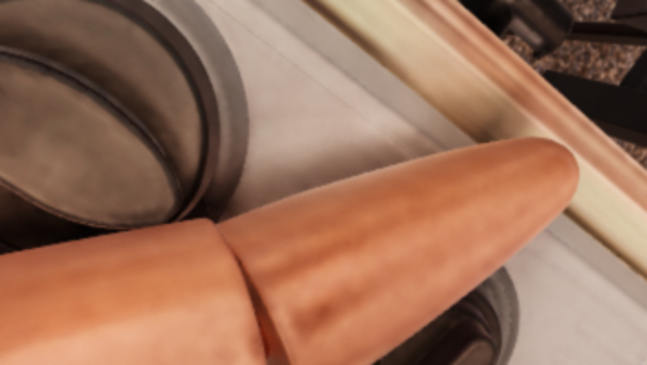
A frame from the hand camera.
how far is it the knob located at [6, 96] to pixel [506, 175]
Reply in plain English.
Close to 7.9 centimetres.
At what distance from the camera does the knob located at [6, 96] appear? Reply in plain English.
10.0 centimetres, roughly.
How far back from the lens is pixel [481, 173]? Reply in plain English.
Looks like 12.0 centimetres.
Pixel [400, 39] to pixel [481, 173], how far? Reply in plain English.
About 3.9 centimetres apart.
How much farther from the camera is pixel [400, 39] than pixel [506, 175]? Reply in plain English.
Close to 2.5 centimetres.
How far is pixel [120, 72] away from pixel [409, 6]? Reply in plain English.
6.2 centimetres
